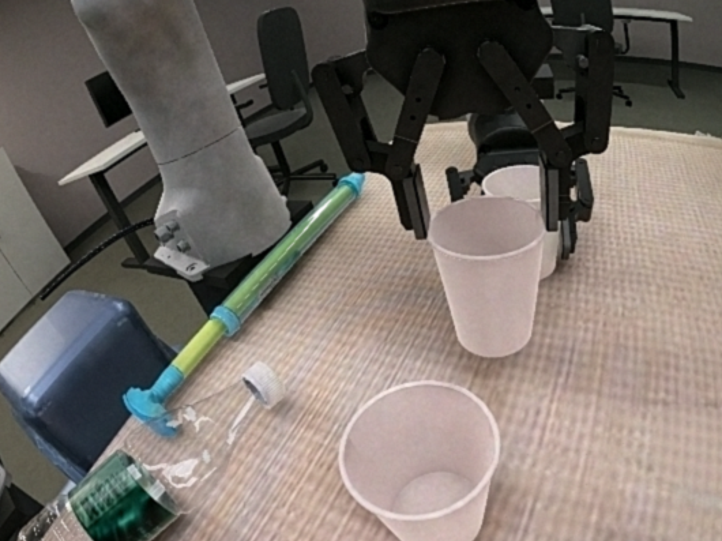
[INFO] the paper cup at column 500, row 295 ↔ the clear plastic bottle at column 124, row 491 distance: 9.6 inches.
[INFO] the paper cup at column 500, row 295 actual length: 3.8 inches.
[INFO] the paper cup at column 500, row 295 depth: 8.6 inches.
